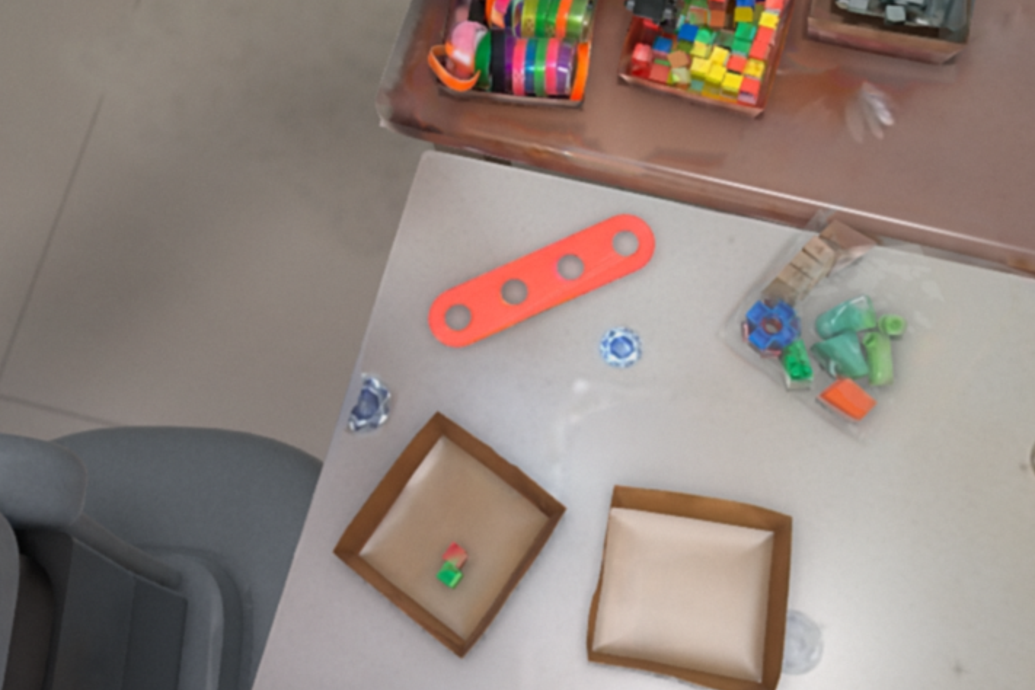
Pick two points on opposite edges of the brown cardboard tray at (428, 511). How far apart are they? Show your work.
Actual size ≈ 13.9 cm
Edge pixels: (395, 605), (504, 459)
Size in pixels = sqrt((504 - 395)^2 + (605 - 459)^2) = 182 px
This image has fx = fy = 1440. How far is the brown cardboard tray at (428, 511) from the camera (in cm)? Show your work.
Distance from the camera = focal length * actual size / size in pixels = 1440 * 13.9 / 182 = 110.0 cm
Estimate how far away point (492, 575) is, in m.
1.127
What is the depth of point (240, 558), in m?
1.618
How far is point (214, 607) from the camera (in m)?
1.530
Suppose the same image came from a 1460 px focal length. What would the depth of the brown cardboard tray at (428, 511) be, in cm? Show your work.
Distance from the camera = focal length * actual size / size in pixels = 1460 * 13.9 / 182 = 111.5 cm
